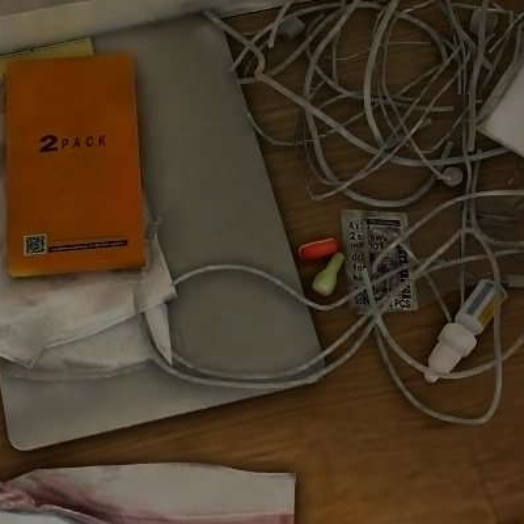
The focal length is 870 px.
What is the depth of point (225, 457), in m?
0.578
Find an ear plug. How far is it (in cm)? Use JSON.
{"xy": [303, 250], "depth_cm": 62.1}
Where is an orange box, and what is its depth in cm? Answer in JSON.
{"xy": [81, 113], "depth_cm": 63.8}
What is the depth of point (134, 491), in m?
0.560
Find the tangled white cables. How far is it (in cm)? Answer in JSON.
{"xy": [484, 15], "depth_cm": 61.5}
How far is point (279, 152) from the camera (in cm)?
66.1
